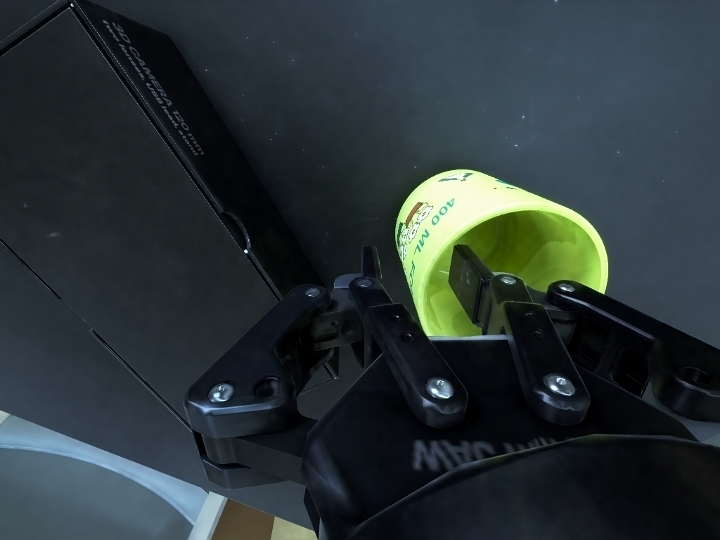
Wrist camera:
Input: left/right distance from the fingertips to the point at 226,3
[A] 96 millimetres right
[B] 96 millimetres left
Output: [B] 96 millimetres left
Input: Give the along-axis distance from the fingertip plane to the black box near 174,91.
[A] 79 millimetres
[B] 34 millimetres
[C] 51 millimetres
[D] 22 millimetres
Output: [B] 34 millimetres
Input: Does the point at 605,72 lie closer than 90 millimetres to the tips of the claw?
[A] No
[B] Yes
Output: [A] No
